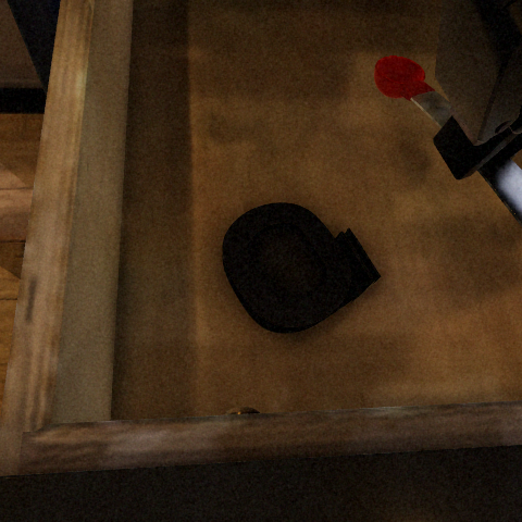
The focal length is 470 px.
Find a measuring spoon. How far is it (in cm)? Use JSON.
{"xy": [520, 197], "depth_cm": 18.0}
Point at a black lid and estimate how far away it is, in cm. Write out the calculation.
Location: (275, 262)
Edges: (258, 206), (328, 317)
Apparent size = √((328 − 258)² + (317 − 206)²) = 131 px
Actual size ≈ 6.4 cm
Distance from the camera = focal length × actual size / apparent size = 470 × 6.4 / 131 = 23.0 cm
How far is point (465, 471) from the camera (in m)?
0.097
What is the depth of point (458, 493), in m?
0.096
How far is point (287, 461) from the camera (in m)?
0.095
